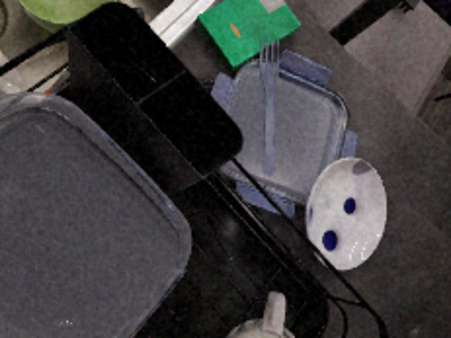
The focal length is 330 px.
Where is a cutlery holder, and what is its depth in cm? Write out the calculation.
Location: (112, 108)
Edges: (76, 20), (212, 173)
Size in the image = sqrt((212 - 76)^2 + (173 - 20)^2) = 205 px
True size: about 16.6 cm
Distance from the camera = focal length * true size / size in the image = 330 * 16.6 / 205 = 26.7 cm
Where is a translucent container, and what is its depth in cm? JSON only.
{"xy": [4, 276], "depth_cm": 22.7}
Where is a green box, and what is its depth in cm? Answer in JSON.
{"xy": [231, 18], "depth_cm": 43.4}
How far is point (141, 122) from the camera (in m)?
0.247
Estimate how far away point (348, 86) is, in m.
0.493
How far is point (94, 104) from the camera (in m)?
0.300
